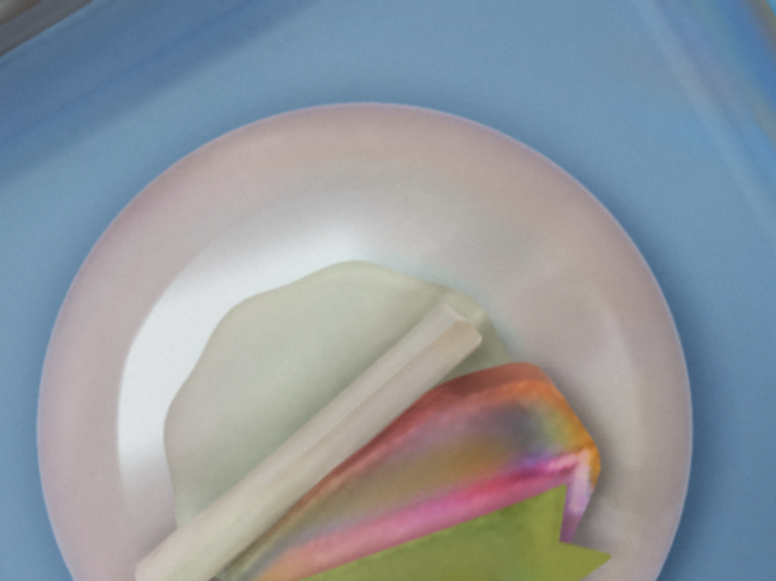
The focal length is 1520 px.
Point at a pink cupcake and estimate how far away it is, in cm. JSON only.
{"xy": [388, 386], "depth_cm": 13.6}
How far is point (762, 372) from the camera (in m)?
0.186
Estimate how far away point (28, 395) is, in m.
0.184
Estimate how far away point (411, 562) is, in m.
0.133
